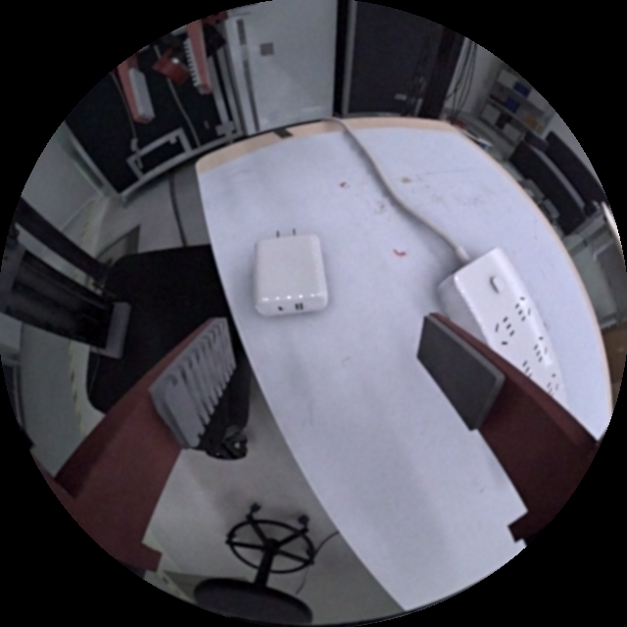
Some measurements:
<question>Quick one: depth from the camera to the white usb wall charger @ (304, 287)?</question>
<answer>0.132 m</answer>
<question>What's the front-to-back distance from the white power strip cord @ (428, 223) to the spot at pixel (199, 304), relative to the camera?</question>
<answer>0.335 m</answer>
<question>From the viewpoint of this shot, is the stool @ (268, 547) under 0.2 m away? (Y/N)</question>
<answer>N</answer>
